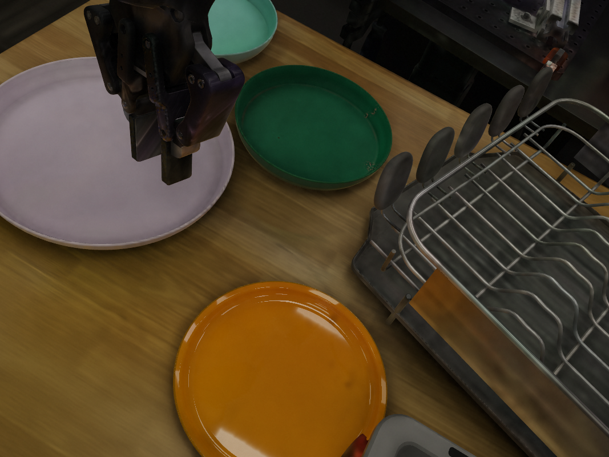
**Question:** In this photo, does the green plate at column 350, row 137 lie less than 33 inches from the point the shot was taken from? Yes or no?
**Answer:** yes

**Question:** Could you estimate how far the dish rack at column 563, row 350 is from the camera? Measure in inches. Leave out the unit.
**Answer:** 20.6

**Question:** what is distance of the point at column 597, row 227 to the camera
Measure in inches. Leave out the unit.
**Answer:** 25.0

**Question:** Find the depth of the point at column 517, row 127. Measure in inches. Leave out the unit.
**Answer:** 21.4

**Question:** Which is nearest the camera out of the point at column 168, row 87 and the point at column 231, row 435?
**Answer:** point at column 168, row 87

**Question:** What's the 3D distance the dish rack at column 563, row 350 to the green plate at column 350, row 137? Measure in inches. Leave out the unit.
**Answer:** 12.7

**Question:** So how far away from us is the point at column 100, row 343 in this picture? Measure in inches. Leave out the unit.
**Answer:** 17.9

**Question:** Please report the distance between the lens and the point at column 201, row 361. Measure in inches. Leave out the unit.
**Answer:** 18.2

